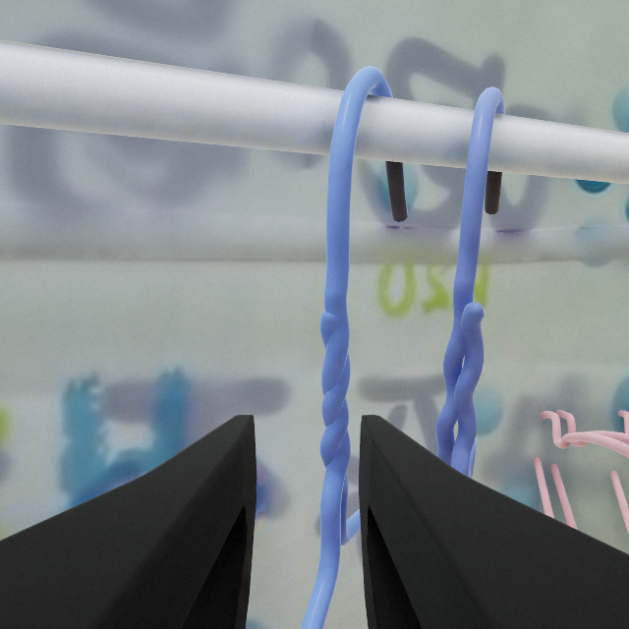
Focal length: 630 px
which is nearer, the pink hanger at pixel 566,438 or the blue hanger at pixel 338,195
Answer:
I'd say the blue hanger.
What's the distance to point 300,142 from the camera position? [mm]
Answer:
Maybe 116 mm.
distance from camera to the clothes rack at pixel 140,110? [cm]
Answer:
It's roughly 10.2 cm from the lens.
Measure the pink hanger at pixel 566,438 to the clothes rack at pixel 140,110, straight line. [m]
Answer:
That's roughly 0.272 m.
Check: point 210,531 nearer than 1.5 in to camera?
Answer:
No.
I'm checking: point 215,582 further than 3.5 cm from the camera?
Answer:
Yes.
